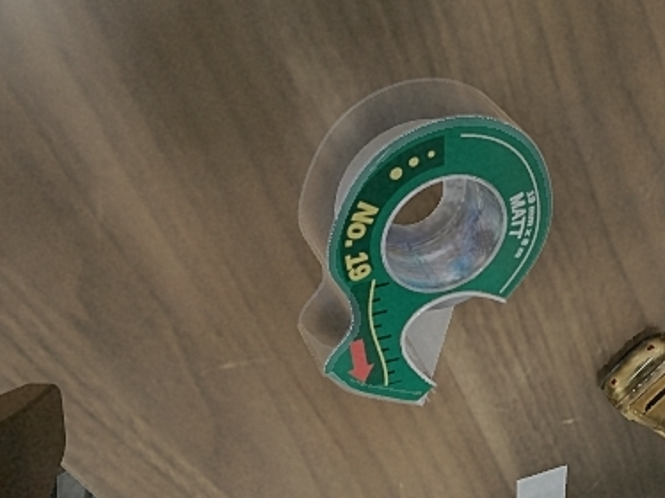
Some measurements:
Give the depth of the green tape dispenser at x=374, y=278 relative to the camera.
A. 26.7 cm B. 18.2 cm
B.
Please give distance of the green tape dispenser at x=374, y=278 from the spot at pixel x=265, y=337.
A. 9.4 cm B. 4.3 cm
B.
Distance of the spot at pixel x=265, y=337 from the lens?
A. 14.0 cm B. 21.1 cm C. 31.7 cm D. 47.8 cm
B.
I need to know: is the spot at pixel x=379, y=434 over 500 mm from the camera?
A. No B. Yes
A.
